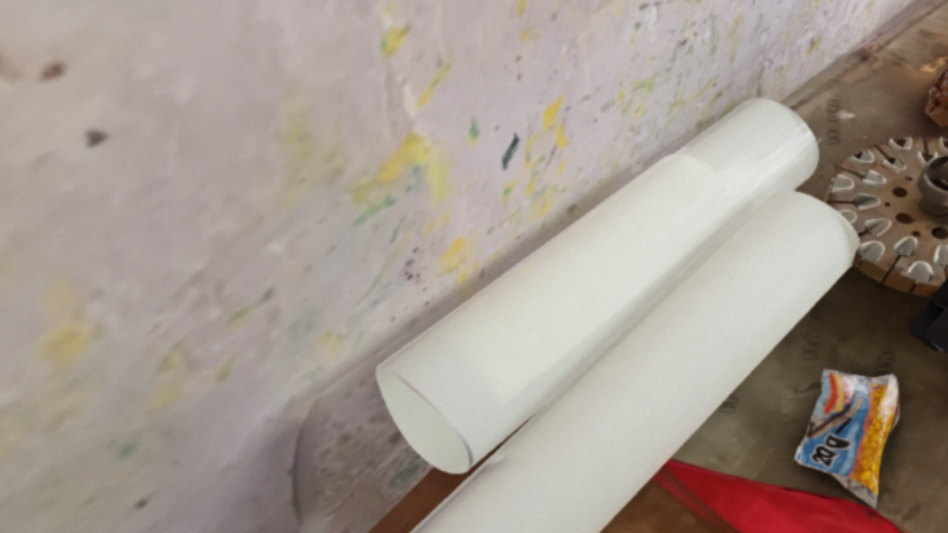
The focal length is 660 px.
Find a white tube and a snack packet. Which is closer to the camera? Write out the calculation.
White tube: at (614, 447), depth ≈ 37.1 cm
Snack packet: at (847, 418), depth ≈ 41.3 cm
Comparison: 37.1 < 41.3
Closer to the camera: white tube
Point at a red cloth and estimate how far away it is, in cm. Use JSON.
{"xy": [795, 528], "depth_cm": 40.1}
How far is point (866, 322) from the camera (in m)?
0.464
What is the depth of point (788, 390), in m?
0.446
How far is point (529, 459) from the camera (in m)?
0.368
